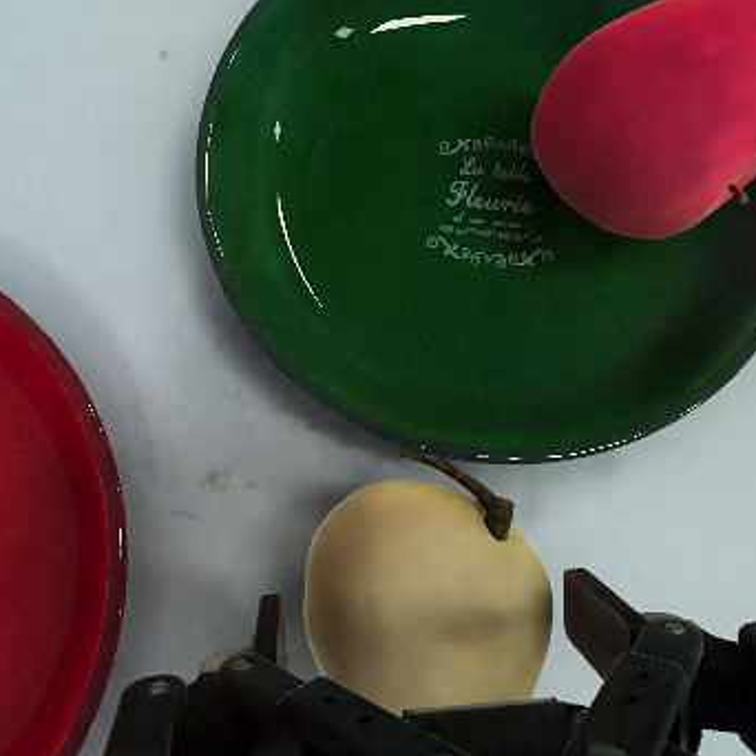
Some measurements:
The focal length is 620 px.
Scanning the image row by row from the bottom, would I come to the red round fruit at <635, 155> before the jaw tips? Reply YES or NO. NO.
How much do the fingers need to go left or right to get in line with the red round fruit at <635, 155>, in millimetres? Right: 68 mm.
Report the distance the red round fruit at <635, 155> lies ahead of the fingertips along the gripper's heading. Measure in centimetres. Approx. 1.2 cm.
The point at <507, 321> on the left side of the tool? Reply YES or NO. NO.
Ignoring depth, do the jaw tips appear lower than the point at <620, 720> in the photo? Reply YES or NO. NO.
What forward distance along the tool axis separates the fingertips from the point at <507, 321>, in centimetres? Approx. 6.1 cm.
